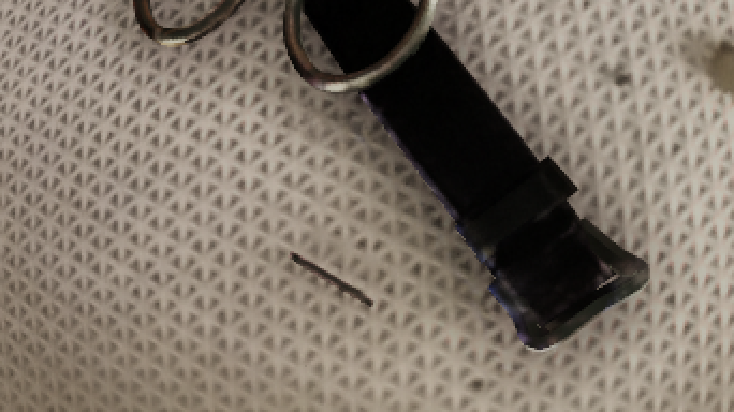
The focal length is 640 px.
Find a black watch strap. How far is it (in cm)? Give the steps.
Position in the image: (539, 243)
Endpoints: (382, 81), (597, 317)
Size in pixels = √((597 - 382)² + (317 - 81)²) = 319 px
True size ≈ 4.0 cm
Depth = focal length · true size / size in pixels = 640 · 4.0 / 319 = 8.0 cm
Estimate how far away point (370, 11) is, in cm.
8.4
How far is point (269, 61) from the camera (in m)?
0.09
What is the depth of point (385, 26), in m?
0.08
